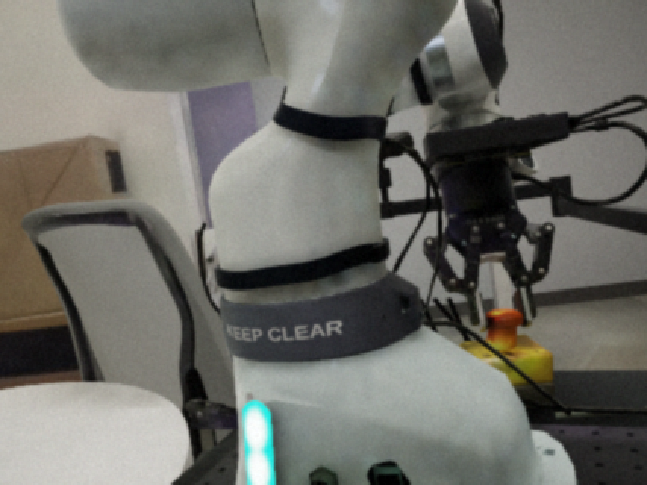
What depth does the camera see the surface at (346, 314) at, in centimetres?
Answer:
Approximately 31.8 centimeters.
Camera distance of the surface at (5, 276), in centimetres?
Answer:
Approximately 177.3 centimeters.
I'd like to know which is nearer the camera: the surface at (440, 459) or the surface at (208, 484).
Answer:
The surface at (440, 459).
